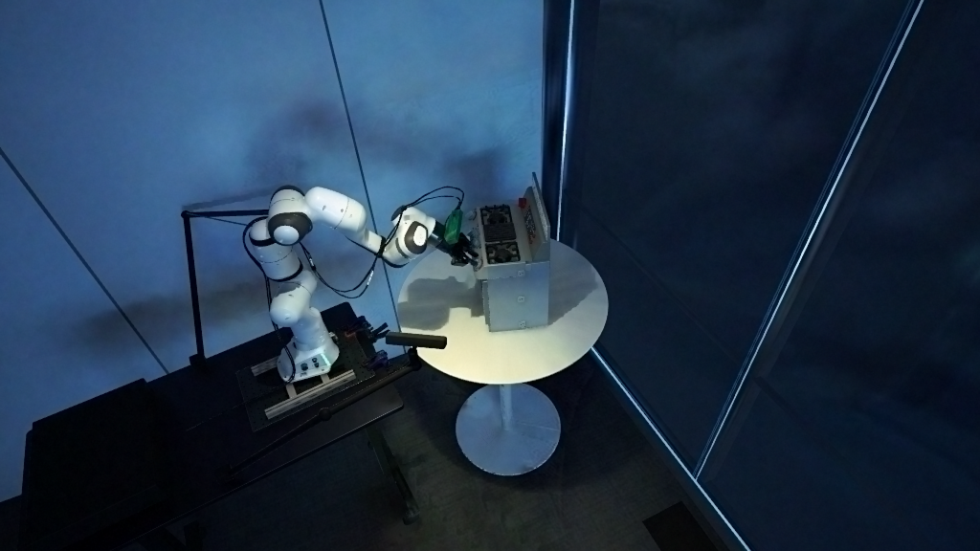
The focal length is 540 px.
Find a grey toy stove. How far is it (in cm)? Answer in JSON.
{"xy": [509, 237], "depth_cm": 205.6}
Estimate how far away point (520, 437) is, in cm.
298.8
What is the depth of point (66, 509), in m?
1.615
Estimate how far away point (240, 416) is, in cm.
193.0
